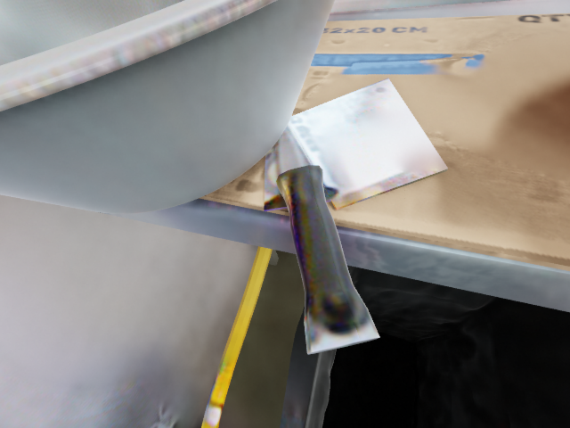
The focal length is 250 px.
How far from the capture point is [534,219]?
0.11m

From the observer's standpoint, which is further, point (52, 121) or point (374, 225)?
point (374, 225)

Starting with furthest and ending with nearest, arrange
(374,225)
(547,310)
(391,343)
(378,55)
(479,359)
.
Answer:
(391,343) → (479,359) → (547,310) → (378,55) → (374,225)

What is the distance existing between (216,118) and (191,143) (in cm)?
1.3

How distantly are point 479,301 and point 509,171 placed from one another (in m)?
0.38

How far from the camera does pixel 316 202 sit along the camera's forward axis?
11.1cm

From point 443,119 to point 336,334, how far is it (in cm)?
14.6

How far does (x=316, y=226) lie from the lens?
0.10m

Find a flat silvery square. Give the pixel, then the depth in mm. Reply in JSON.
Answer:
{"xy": [355, 152], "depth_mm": 144}

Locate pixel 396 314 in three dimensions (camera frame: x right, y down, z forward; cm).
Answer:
(26.0, 23.5, 58.4)

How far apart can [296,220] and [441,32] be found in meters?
0.23

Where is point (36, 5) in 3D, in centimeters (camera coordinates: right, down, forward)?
(-18.3, -15.3, 17.9)

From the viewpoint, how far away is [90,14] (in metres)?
0.20

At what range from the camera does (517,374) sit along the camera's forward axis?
341 millimetres

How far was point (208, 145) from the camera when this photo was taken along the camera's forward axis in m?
0.09

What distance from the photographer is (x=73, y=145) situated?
6.4 centimetres

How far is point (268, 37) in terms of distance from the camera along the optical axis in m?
0.07

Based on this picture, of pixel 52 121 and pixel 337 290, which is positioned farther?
pixel 337 290
